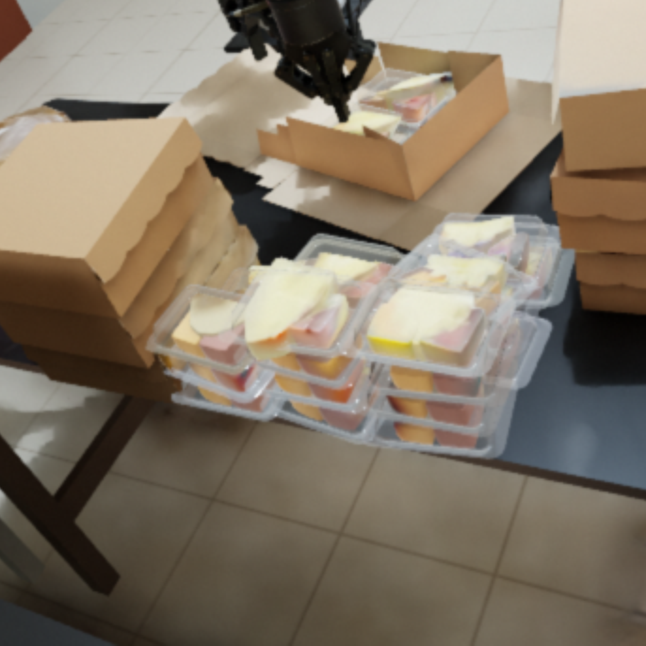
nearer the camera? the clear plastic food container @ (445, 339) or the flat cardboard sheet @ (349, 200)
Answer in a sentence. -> The clear plastic food container is closest.
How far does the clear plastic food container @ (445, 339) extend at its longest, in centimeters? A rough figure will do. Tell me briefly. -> Best guess, 12 cm.
